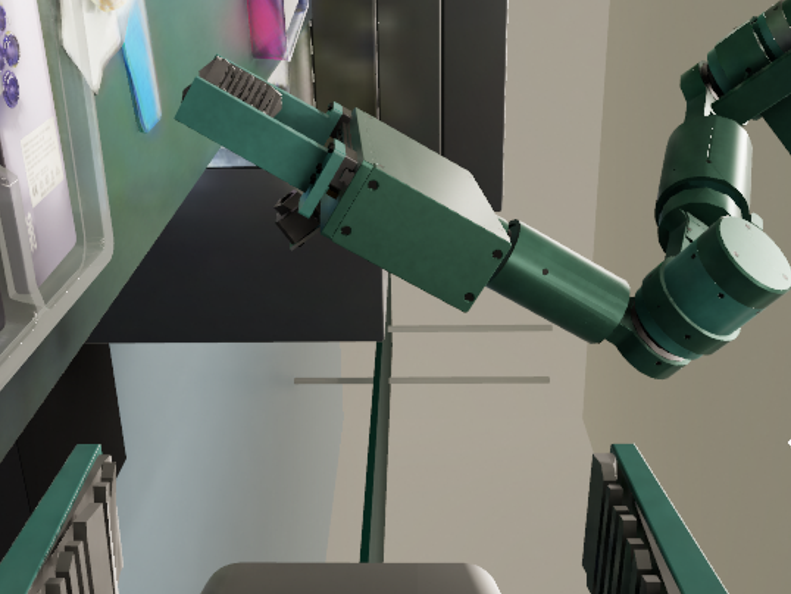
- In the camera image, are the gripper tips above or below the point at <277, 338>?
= below
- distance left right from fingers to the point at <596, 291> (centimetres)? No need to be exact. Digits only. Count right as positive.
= 14
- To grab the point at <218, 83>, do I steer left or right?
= left
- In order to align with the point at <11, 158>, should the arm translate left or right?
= left
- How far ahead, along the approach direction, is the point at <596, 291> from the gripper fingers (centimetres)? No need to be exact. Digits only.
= 36
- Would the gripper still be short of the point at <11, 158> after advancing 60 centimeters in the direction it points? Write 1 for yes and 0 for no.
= 0
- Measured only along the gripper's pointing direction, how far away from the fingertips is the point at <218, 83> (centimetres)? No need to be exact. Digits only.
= 42
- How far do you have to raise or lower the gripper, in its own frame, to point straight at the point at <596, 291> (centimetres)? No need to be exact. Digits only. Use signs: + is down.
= 11
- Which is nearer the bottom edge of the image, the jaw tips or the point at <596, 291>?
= the jaw tips
